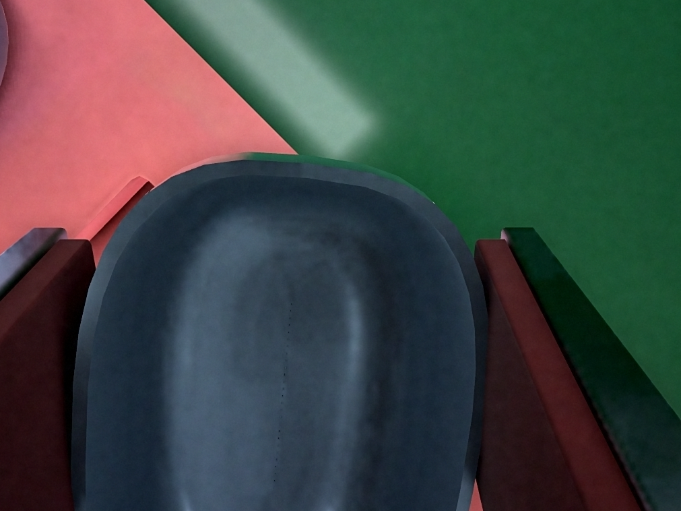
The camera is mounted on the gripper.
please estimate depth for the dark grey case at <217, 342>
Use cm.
Roughly 8.5 cm.
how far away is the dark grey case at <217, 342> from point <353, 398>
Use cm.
About 1.8 cm.
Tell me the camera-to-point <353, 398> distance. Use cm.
Roughly 8.8 cm.
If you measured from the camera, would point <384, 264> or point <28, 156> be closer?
Point <384, 264>.
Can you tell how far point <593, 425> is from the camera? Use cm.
Maybe 4.5 cm.
